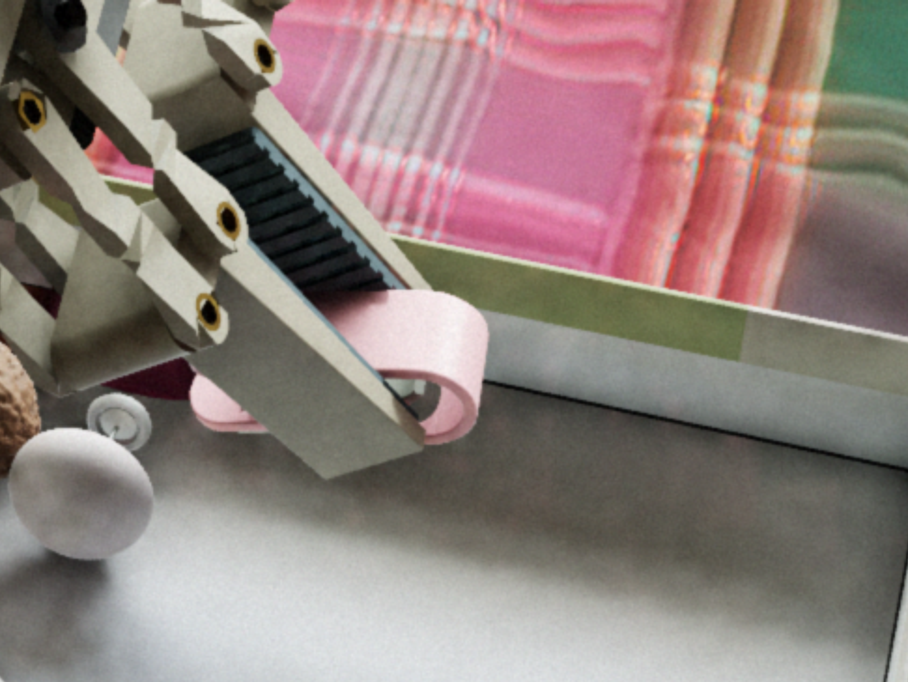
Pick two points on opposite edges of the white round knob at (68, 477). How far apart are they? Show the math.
Physical size ~ 2.5 cm
Opposite edges: (9, 479), (147, 476)
Size in pixels = sqrt((147 - 9)**2 + (479 - 476)**2) = 138 px
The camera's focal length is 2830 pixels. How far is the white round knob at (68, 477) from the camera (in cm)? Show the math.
Distance from the camera = focal length * physical size / size in pixels = 2830 * 2.5 / 138 = 51.3 cm
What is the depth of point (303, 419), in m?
0.469
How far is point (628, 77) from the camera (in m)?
0.582
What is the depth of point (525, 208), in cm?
56.0
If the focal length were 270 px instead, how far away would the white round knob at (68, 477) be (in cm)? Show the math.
Distance from the camera = focal length * physical size / size in pixels = 270 * 2.5 / 138 = 4.9 cm
